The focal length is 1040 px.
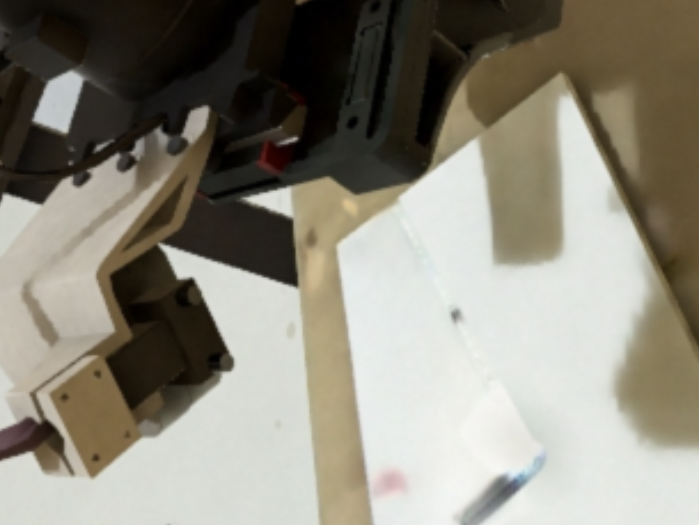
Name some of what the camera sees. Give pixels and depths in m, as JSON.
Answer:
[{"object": "white board", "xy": [528, 326], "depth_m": 0.346}]

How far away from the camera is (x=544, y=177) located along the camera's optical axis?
1.166 ft

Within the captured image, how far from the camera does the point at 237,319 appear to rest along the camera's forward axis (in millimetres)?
1475

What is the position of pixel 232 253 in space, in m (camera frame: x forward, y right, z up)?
(0.841, -0.095, 0.008)

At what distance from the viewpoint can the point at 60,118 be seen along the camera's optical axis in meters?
2.02

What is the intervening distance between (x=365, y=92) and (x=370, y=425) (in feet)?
0.59

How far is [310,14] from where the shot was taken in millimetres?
255

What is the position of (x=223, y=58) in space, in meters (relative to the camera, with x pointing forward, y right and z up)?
(0.237, -0.029, 0.047)

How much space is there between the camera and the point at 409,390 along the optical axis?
37.2 cm

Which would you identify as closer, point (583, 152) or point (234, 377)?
point (583, 152)

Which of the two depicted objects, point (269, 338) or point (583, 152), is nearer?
point (583, 152)

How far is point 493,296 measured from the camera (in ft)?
1.17

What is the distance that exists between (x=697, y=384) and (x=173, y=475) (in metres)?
1.26

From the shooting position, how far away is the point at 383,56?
0.749 feet

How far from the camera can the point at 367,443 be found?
0.38 m

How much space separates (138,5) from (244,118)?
0.118 ft

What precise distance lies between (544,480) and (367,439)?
2.83 inches

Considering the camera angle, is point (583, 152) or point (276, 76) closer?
point (276, 76)
